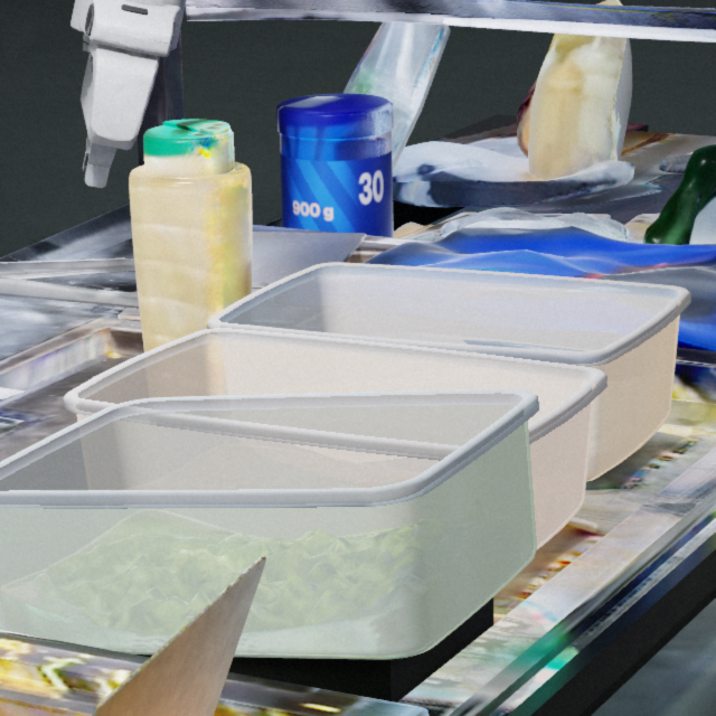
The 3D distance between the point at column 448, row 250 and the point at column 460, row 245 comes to 0.03 m.
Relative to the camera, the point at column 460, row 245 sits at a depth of 2.24 m.
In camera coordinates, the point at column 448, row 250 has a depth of 2.21 m.
